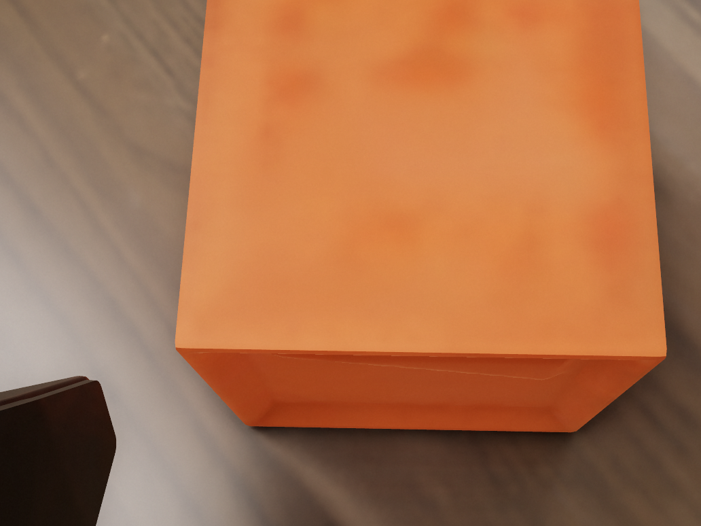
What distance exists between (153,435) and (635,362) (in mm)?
83

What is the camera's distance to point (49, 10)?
181 millimetres

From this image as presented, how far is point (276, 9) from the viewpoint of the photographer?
11.6 cm

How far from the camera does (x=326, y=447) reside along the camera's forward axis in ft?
0.500

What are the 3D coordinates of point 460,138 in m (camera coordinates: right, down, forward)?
(0.013, -0.014, 0.109)

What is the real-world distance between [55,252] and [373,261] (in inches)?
3.19

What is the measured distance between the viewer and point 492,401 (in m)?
0.142

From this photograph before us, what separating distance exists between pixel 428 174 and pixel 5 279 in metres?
0.089

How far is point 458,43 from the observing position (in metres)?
0.113

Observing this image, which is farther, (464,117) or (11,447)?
(464,117)

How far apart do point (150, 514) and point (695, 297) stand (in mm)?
97

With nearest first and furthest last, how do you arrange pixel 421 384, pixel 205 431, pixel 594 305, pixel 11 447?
1. pixel 11 447
2. pixel 594 305
3. pixel 421 384
4. pixel 205 431

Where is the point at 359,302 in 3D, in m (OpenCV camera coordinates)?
(0.001, 0.004, 0.103)

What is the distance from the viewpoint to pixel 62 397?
0.306 feet

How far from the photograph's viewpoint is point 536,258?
10.4 centimetres

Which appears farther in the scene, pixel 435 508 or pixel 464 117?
pixel 435 508

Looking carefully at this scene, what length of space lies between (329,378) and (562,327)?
39 mm

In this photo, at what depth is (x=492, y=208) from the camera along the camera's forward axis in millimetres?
106

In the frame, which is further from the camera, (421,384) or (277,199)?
(421,384)

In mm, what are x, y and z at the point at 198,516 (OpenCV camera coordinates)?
(-24, 40, 150)

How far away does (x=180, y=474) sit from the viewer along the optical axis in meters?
0.152

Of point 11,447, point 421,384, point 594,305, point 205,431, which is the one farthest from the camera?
point 205,431
